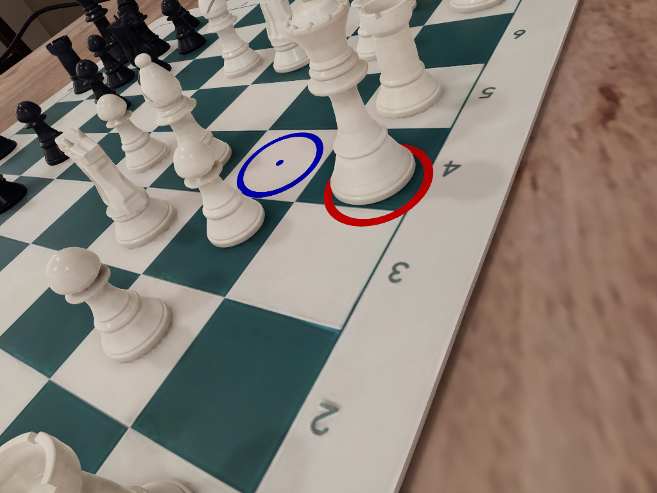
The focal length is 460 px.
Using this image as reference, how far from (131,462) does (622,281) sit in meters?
0.109

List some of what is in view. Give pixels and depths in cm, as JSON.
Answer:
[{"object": "black pawn", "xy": [184, 36], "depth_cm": 29.8}, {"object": "white rook", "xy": [403, 88], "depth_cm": 15.4}, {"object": "white chess queen", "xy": [376, 163], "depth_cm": 12.8}, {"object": "white pawn", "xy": [131, 325], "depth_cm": 12.0}, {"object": "white bishop", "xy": [156, 83], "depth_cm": 15.8}, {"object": "white knight", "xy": [133, 209], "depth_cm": 15.4}]

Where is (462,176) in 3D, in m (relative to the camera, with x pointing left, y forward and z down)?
(-0.037, 0.127, -0.019)

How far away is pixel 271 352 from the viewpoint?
0.353 feet

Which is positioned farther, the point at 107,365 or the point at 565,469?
the point at 107,365

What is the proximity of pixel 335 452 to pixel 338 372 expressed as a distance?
1.7 cm

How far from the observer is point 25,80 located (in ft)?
1.464

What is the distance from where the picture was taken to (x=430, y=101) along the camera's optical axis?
156 millimetres

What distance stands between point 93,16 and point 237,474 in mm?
343

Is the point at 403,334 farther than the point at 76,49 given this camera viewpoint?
No

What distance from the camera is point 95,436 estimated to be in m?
0.109

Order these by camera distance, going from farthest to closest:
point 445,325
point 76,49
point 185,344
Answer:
point 76,49
point 185,344
point 445,325

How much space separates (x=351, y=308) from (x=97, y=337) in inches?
3.05

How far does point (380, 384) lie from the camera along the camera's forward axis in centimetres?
9.2

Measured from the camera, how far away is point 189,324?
12.4 cm

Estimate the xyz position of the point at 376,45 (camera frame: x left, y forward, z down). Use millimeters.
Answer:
(-15, 149, -65)

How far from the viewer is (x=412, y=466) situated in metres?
0.083

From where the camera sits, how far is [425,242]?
0.115 metres
